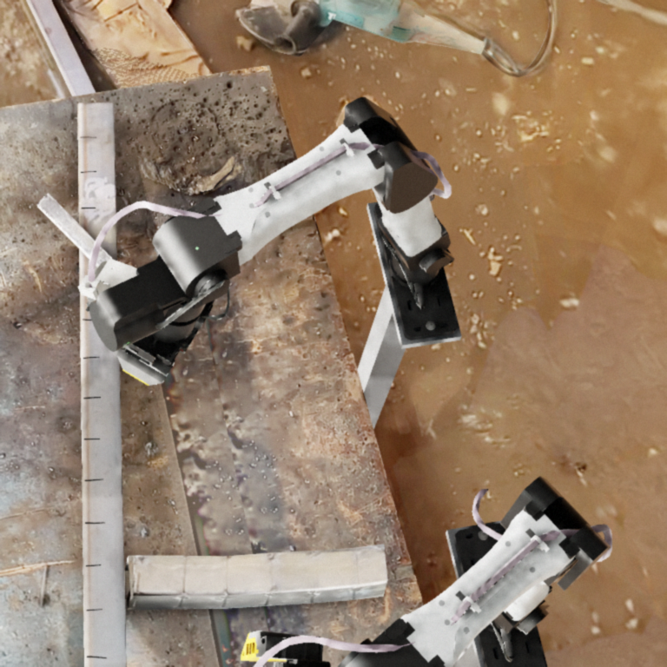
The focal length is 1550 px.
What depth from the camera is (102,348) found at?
1.901 metres

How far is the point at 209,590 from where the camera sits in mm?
1787

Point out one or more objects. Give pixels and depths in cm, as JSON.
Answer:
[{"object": "grey rectangular beam", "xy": [99, 626], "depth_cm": 176.4}, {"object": "grey flat bar", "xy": [75, 229], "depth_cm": 195.4}]

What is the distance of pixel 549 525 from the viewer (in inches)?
55.98

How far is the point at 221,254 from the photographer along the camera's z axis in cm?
154.4

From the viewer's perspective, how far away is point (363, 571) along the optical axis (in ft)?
5.936

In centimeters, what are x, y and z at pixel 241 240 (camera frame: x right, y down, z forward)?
(-9.3, -9.3, 154.8)

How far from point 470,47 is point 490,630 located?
1.744 metres

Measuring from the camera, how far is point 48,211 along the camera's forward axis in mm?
1960

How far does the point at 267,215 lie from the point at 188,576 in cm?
47.2

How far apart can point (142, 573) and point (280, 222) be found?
0.469 metres

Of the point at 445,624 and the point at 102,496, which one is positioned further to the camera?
the point at 102,496

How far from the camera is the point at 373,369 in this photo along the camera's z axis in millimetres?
2292

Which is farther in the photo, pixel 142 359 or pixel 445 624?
pixel 142 359

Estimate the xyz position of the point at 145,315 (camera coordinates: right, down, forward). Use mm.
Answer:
(-193, -18, 1589)

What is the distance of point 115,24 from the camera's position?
3.246m

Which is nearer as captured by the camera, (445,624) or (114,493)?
(445,624)

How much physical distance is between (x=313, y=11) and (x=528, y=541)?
2023 mm
